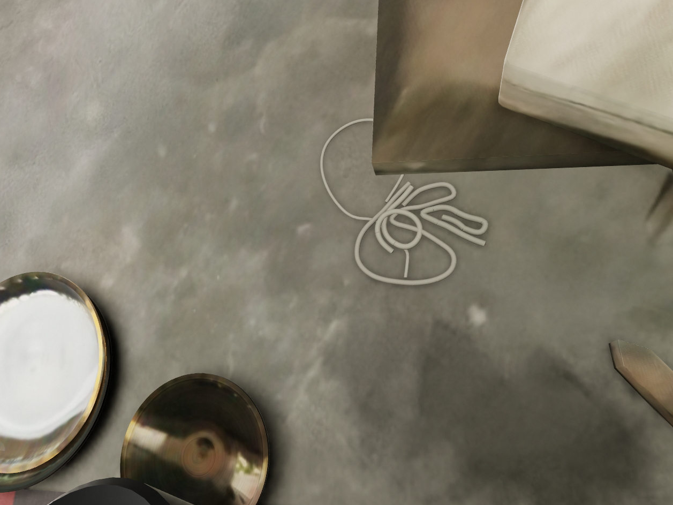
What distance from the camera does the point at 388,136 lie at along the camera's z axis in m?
0.435

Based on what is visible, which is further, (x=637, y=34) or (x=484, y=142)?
(x=484, y=142)

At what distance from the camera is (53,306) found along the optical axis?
2.597ft

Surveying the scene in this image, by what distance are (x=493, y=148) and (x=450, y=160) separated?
0.037 meters

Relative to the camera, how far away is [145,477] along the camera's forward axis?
2.129 feet

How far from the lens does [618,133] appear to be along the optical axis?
36.3 cm

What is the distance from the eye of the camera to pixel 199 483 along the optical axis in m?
0.641

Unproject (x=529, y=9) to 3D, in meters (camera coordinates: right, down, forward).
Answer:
(0.150, -0.189, 0.370)

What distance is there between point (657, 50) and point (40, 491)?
36.67 inches

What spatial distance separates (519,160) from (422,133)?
8.7 cm

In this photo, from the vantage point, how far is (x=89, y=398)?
2.360 ft

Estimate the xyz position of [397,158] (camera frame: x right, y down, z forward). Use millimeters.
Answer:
(55, -85, 426)

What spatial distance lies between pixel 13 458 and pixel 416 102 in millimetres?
780

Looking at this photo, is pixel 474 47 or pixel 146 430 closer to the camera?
pixel 474 47

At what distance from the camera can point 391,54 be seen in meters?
0.461

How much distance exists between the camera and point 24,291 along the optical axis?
31.52 inches

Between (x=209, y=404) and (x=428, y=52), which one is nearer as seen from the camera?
(x=428, y=52)
